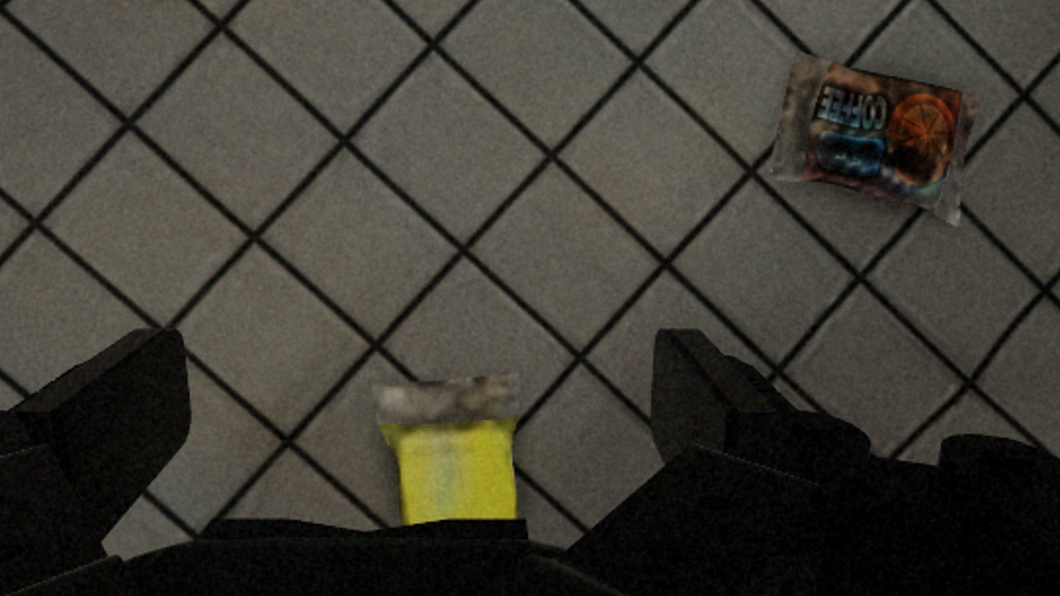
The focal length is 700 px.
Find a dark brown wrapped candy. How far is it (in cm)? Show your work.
Pixel: (881, 149)
Endpoints: (780, 114), (963, 158)
Size in pixels = √((963 − 780)² + (158 − 114)²) = 188 px
Real size ≈ 5.9 cm
Depth = focal length × real size ÷ size in pixels = 700 × 5.9 ÷ 188 = 22.0 cm
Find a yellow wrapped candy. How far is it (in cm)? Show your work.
Pixel: (472, 469)
Endpoints: (393, 454), (511, 444)
Size in pixels = √((511 − 393)² + (454 − 444)²) = 118 px
Real size ≈ 3.4 cm
Depth = focal length × real size ÷ size in pixels = 700 × 3.4 ÷ 118 = 20.2 cm
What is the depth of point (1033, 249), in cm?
22.0
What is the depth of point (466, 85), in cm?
20.7
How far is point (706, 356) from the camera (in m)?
0.110
